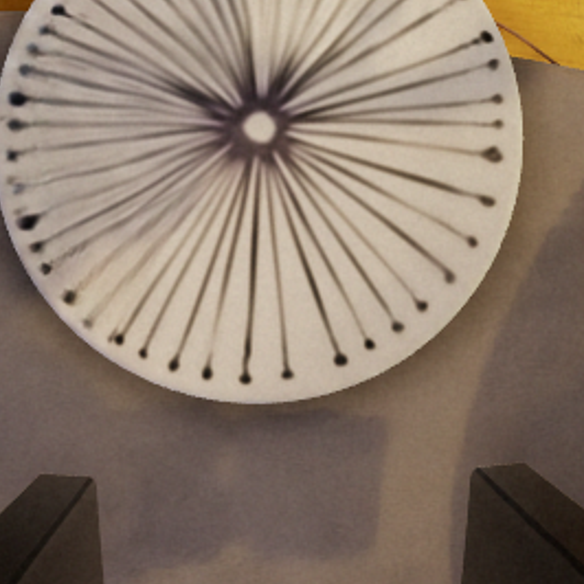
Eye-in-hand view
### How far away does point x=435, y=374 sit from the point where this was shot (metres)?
0.130 metres

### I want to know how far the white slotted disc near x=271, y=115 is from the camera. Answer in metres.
0.112 metres

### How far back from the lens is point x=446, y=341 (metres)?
0.129 metres

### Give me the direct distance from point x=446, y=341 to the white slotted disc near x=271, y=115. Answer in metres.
0.058 metres

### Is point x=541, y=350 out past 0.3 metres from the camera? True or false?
false

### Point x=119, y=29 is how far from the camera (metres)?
0.108 metres

